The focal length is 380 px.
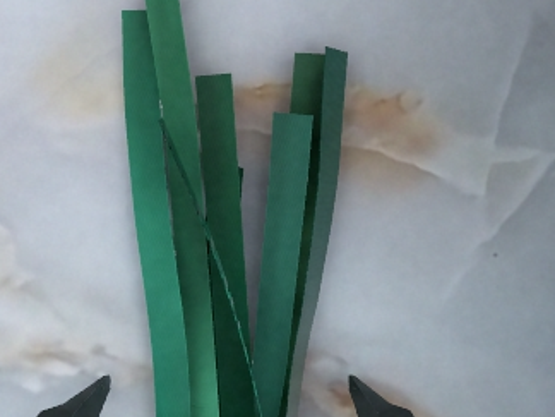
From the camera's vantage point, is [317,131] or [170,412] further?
[170,412]

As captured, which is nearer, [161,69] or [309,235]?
[161,69]

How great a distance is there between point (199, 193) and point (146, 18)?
78 millimetres

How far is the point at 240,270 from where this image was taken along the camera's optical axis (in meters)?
0.173

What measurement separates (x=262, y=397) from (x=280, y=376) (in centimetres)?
1.4

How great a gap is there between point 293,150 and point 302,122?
12mm

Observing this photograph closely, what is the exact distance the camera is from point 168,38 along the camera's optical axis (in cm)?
14.5

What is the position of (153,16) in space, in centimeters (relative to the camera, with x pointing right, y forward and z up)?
(-5.2, 14.4, 7.9)

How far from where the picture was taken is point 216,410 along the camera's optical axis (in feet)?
0.624

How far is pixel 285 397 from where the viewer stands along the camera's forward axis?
0.644 ft

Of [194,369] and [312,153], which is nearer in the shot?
[312,153]

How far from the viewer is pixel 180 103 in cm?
15.3

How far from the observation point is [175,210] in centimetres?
16.8

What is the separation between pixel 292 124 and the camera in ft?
0.495

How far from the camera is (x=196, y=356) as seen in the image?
7.29 inches

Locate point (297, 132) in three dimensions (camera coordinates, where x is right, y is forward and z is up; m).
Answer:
(0.006, 0.152, 0.031)
